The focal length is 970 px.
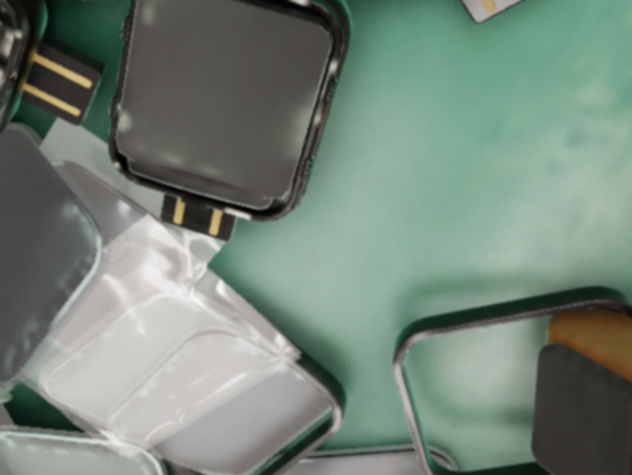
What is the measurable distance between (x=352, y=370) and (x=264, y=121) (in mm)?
61

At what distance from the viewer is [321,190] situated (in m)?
0.169

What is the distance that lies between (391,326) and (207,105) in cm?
5.9

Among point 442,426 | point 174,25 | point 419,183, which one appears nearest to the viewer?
point 174,25

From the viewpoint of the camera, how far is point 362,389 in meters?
0.192

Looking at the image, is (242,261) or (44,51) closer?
(44,51)

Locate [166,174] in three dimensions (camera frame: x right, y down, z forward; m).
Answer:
(-0.024, -0.010, 0.158)

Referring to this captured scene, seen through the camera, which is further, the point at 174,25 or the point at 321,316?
the point at 321,316

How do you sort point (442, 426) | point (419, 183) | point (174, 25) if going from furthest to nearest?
1. point (442, 426)
2. point (419, 183)
3. point (174, 25)

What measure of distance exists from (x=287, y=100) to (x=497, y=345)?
6.5cm

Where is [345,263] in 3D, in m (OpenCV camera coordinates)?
(0.005, 0.005, 0.177)

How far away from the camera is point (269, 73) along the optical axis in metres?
0.145

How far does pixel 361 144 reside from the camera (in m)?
0.163

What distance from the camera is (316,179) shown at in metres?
0.168

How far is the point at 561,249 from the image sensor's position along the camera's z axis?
168 mm

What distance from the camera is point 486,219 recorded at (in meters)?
0.167

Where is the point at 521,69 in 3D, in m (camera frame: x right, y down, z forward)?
(0.032, -0.026, 0.152)

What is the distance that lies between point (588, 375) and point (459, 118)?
0.045 m

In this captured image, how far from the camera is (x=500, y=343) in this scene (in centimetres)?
18.1

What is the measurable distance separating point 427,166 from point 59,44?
0.209 feet

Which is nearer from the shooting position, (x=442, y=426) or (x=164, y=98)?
(x=164, y=98)

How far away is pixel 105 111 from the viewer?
168 mm

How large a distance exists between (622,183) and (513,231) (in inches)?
0.76
